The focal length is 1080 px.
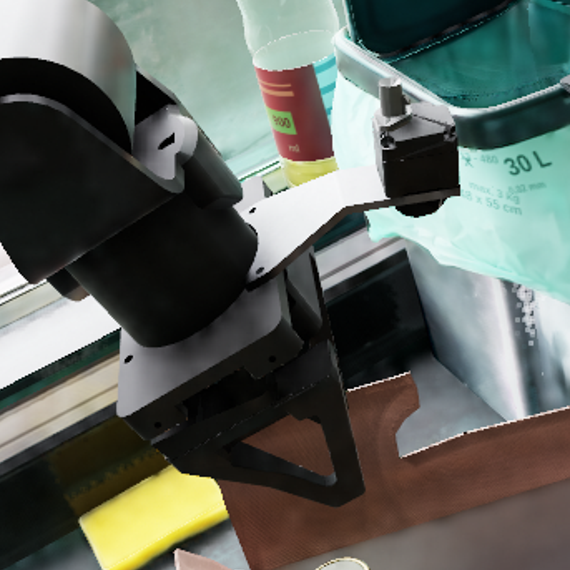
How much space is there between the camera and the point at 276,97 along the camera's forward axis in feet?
2.922

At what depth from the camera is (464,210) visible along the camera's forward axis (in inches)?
28.18

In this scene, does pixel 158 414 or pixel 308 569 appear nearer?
pixel 158 414

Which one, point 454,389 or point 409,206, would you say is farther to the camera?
point 454,389

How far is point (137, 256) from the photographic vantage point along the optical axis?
1.132 feet

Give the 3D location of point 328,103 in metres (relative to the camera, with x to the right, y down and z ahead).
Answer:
(0.035, -0.145, 0.885)

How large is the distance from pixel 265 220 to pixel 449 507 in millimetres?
221

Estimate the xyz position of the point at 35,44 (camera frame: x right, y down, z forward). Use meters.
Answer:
(-0.070, -0.067, 0.316)

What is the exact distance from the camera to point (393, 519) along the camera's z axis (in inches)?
21.09

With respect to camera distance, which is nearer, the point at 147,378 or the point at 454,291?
the point at 147,378

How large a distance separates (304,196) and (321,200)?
1.0 centimetres

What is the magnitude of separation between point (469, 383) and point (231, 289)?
587mm

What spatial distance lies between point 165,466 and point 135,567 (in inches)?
4.13

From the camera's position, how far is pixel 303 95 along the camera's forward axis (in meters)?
0.879

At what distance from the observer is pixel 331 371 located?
0.356m

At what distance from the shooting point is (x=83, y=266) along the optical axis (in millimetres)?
350

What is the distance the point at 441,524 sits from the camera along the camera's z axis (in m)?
0.540

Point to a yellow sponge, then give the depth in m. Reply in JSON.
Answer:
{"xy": [170, 524], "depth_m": 0.854}
